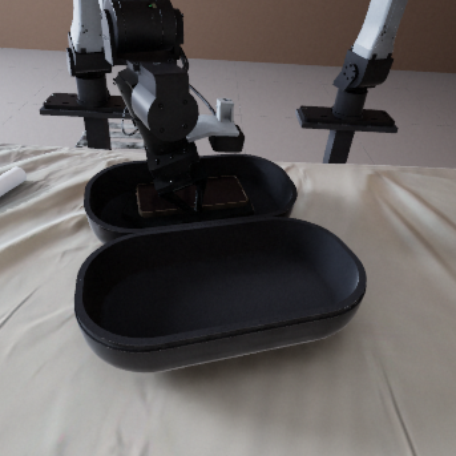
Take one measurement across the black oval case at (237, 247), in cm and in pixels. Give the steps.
Actual size ≈ 29.4 cm
Endpoints: (75, 280), (328, 230)
Size in pixels = √((328 - 75)² + (280 - 230)²) = 258 px
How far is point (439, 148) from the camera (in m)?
1.959
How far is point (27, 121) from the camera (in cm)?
195.0
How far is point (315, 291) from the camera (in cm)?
43.9
